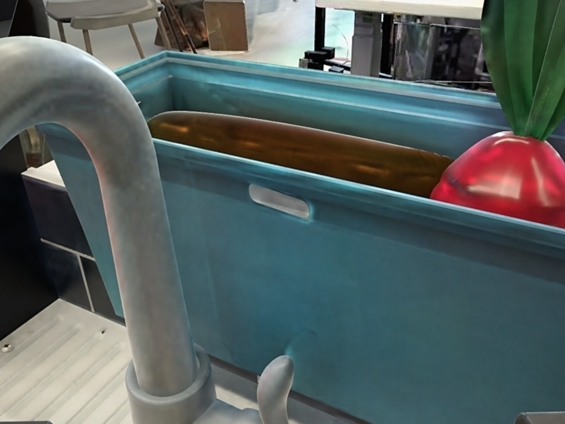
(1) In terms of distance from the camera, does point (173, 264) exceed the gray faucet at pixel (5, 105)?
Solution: Yes.
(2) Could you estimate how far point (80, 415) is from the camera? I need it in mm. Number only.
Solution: 294
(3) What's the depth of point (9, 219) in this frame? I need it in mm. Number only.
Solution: 326
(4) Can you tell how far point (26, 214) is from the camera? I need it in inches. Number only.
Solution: 13.2
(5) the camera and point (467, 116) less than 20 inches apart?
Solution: Yes.
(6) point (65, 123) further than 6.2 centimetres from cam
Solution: Yes.
